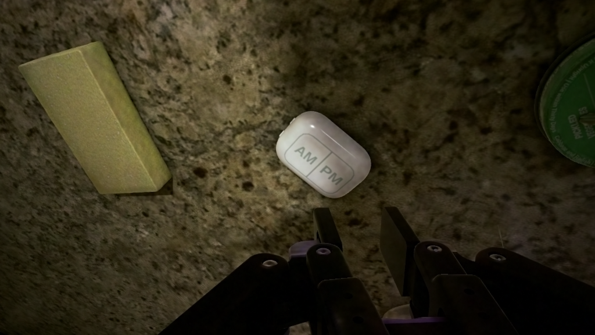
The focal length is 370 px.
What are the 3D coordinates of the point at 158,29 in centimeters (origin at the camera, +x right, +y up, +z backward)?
(-9.0, 9.0, -24.4)

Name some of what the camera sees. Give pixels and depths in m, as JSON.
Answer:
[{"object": "small white case", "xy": [319, 143], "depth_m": 0.229}, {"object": "yellow sponge", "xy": [93, 97], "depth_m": 0.263}]

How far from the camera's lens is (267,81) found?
24.1 centimetres

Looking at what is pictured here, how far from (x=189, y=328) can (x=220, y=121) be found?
0.196 metres

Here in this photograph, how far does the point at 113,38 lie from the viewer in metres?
0.257

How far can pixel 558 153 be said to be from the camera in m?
0.212

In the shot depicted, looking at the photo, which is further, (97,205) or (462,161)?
(97,205)

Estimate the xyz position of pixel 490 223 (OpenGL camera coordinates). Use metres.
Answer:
(0.129, -0.037, -0.249)

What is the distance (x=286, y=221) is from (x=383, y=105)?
12.8cm

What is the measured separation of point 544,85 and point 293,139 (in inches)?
5.40

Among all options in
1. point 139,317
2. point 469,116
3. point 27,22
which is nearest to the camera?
point 469,116

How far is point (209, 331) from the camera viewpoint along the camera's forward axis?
8.8 centimetres

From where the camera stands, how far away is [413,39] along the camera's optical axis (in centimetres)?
20.2

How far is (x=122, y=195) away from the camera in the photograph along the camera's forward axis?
349mm

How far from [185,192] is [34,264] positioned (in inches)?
12.08

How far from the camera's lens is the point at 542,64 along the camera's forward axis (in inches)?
7.49

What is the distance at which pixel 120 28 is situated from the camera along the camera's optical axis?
252mm

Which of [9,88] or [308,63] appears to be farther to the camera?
[9,88]
